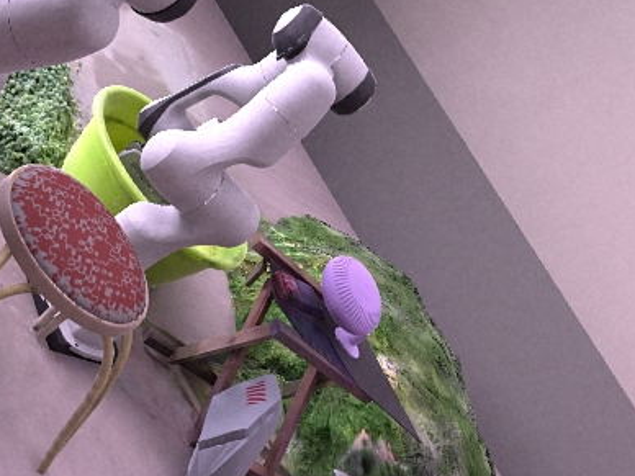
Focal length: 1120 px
Query: how far the dark grey panel at x=378, y=388 from the brown wooden folding stand at x=182, y=357
(A) 0.40 m
(B) 0.19 m
(C) 0.85 m
(D) 1.80 m
Result: A
Query: Find the depth of the round patterned seat at x=84, y=272.
(A) 1.64 m
(B) 1.12 m
Result: A
Query: what depth is point x=481, y=381 at
(A) 7.65 m
(B) 15.37 m
(C) 3.81 m
(D) 30.85 m
Result: C
Query: How far do you reckon the round patterned seat at x=84, y=272 is from the small lilac fan at x=344, y=278?
(A) 0.13 m
(B) 0.38 m
(C) 0.22 m
(D) 0.64 m
Result: D
Query: How far back from the lens is the dark grey panel at x=378, y=388?
(A) 3.39 m
(B) 2.24 m
Result: B
Query: In terms of distance from the camera, does the small lilac fan at x=344, y=278 exceed point x=313, y=449?
(A) Yes
(B) No
Result: B
Query: From point x=35, y=398, how far is point x=313, y=449?
(A) 0.55 m
(B) 0.38 m
(C) 1.15 m
(D) 0.80 m
Result: D
